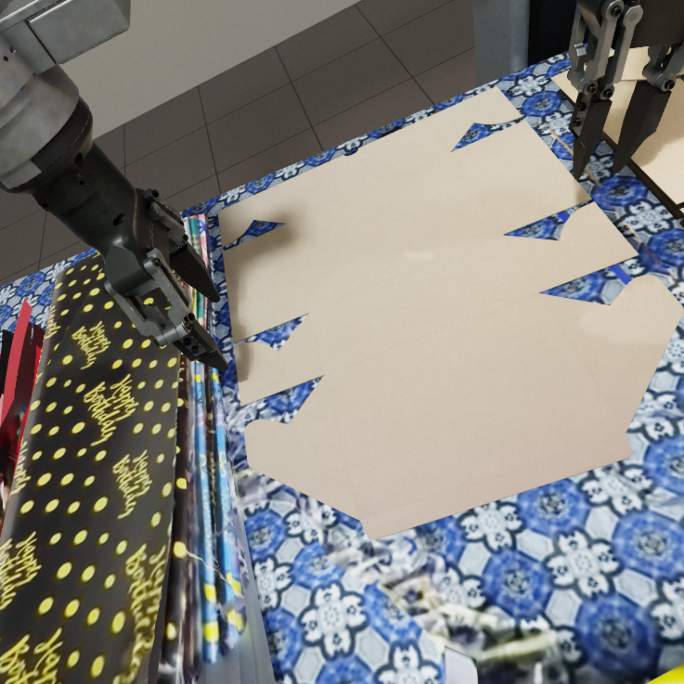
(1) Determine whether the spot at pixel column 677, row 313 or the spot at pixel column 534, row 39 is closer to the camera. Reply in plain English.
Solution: the spot at pixel column 677, row 313
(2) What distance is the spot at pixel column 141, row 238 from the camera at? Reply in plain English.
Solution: About 14.4 in.
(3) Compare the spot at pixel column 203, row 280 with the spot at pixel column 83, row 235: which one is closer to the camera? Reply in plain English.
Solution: Looks like the spot at pixel column 83, row 235.
